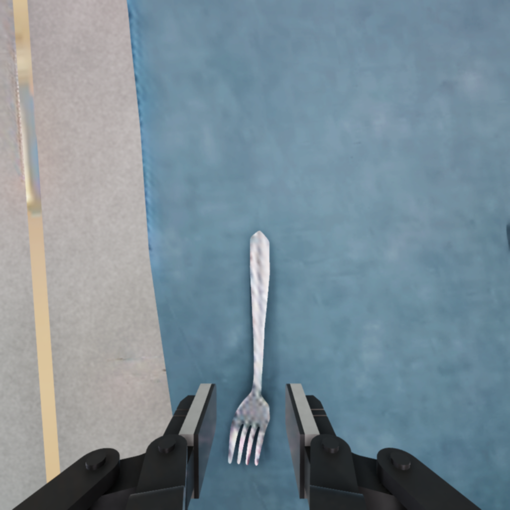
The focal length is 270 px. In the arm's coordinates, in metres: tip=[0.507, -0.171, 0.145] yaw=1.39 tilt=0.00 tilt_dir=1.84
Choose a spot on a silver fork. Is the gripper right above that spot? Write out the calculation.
Silver fork: pixel (256, 417)
Where the gripper would land: (252, 342)
Gap right in the picture ≈ 0.003 m
Gap up in the picture ≈ -0.056 m
Picture right, in the arm's axes = (cos(yaw), sin(yaw)) = (cos(1.39), sin(1.39)) = (0.180, 0.984)
Picture up, in the arm's axes = (-sin(yaw), cos(yaw)) = (-0.984, 0.180)
Move = gap right · picture right + gap up · picture up = 0.003 · (0.180, 0.984) + (-0.056) · (-0.984, 0.180) = (0.056, -0.007) m
Goal = tip + move = (0.507, -0.171) + (0.056, -0.007) = (0.563, -0.178) m
Length of the move = √(0.056² + (-0.007)²) = 0.056 m
Lined up (within 0.02 m)? 0.056 ≥ 0.02, so no
